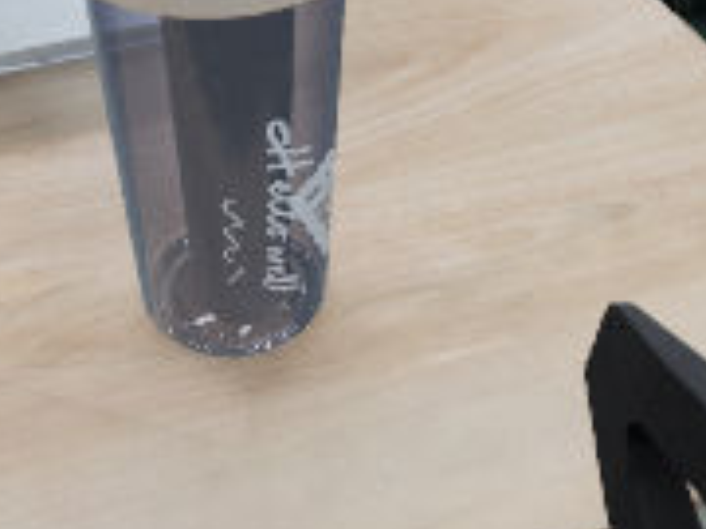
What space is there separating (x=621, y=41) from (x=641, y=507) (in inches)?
15.73

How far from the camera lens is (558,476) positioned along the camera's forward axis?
0.297m

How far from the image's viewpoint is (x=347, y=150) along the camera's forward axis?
395mm

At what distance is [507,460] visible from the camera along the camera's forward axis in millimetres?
299

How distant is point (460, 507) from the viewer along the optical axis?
0.287m

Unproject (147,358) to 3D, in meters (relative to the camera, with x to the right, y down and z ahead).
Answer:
(-0.077, 0.035, 0.315)

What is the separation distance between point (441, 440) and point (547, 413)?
0.040 meters

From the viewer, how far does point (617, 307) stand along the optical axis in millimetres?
110

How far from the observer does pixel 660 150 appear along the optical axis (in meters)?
0.408

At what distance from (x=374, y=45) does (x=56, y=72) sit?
0.161 m

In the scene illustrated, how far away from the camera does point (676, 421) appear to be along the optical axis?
3.70 inches

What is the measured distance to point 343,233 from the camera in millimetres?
362

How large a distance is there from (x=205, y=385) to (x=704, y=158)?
0.250 metres

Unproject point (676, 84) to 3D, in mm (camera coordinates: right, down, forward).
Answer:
(157, -89, 441)

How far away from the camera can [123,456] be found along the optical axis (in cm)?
28.9

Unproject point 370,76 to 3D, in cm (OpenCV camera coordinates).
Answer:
(0.8, -9.3, 43.1)
